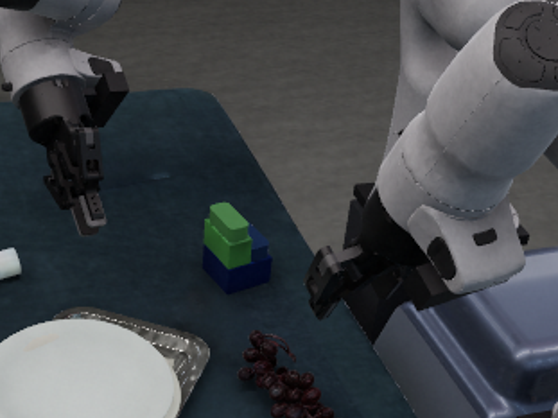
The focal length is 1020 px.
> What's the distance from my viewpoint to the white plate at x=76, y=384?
109.8 centimetres.
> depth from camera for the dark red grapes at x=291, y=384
108.7 centimetres.
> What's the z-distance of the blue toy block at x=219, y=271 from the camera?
128.2 centimetres.
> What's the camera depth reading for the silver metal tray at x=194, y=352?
117.0 centimetres.
